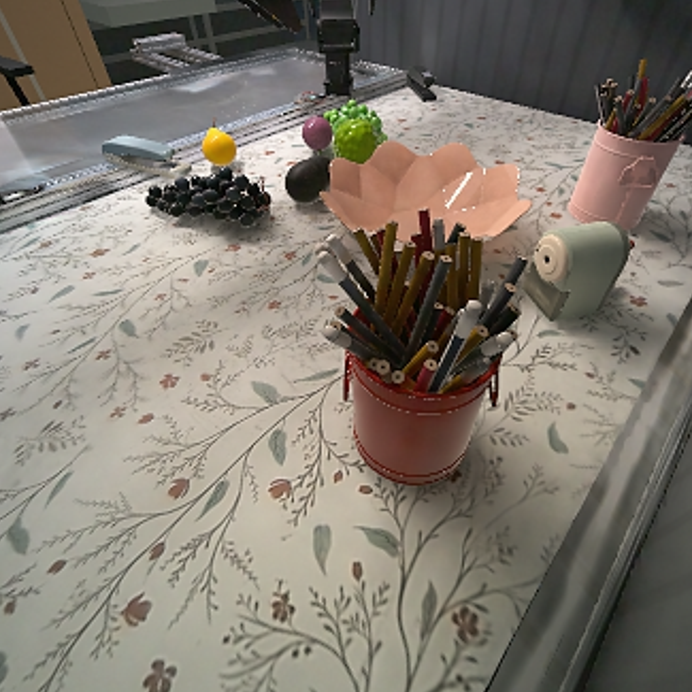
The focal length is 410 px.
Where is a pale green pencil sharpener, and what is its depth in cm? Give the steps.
Location: (561, 262)
Edges: (549, 319), (598, 221)
Apparent size = sqrt((598 - 549)^2 + (319 - 221)^2) = 110 px
Actual size: about 10.3 cm
Distance = focal length * actual size / apparent size = 410 * 10.3 / 110 = 38.4 cm
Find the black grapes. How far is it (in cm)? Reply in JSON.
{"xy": [203, 199], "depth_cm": 50.8}
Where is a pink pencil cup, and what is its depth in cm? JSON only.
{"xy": [629, 171], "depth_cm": 49.1}
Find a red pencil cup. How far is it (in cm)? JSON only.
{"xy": [405, 418], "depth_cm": 24.3}
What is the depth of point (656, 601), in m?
0.23
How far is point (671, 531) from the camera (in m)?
0.27
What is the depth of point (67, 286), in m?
0.47
